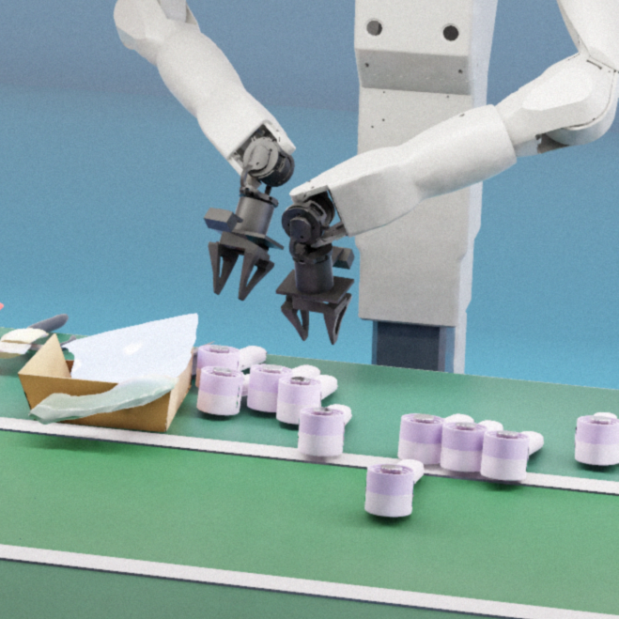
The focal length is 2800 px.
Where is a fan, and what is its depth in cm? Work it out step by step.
Position in the image: (497, 456)
Edges: (511, 480), (513, 431)
Size in the image = √((513 - 511)² + (480 - 431)²) = 49 px
True size ≈ 7.0 cm
Distance = focal length · true size / size in the image = 2800 · 7.0 / 49 = 400.0 cm
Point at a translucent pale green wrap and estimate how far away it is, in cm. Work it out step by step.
Position in the image: (125, 390)
Edges: (29, 413), (176, 383)
Size in the image = √((176 - 29)² + (413 - 383)²) = 150 px
True size ≈ 21.5 cm
Distance = focal length · true size / size in the image = 2800 · 21.5 / 150 = 401.3 cm
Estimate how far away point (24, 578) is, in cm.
356.0
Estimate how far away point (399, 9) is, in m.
4.325
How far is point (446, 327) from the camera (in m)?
4.541
